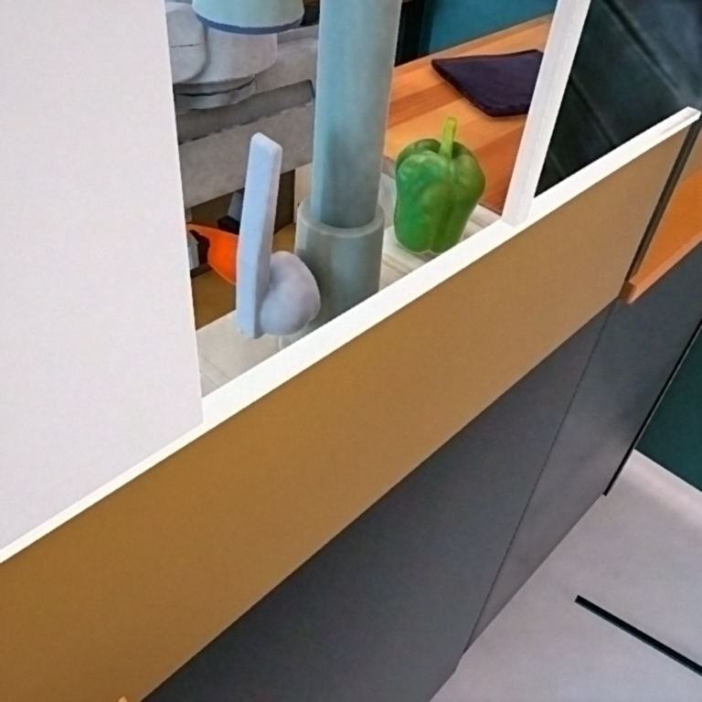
[INFO] grip width for the green bell pepper: 4.6 centimeters
[INFO] dist the tap spout at (347,195) to the green bell pepper at (431,169): 10.4 centimeters
[INFO] real distance the dark purple cloth at (515,89) to the tap lever at (291,300): 38.2 centimeters
[INFO] depth at the tap lever: 27.0 centimeters
[INFO] the dark purple cloth camera range: 56.4 centimeters
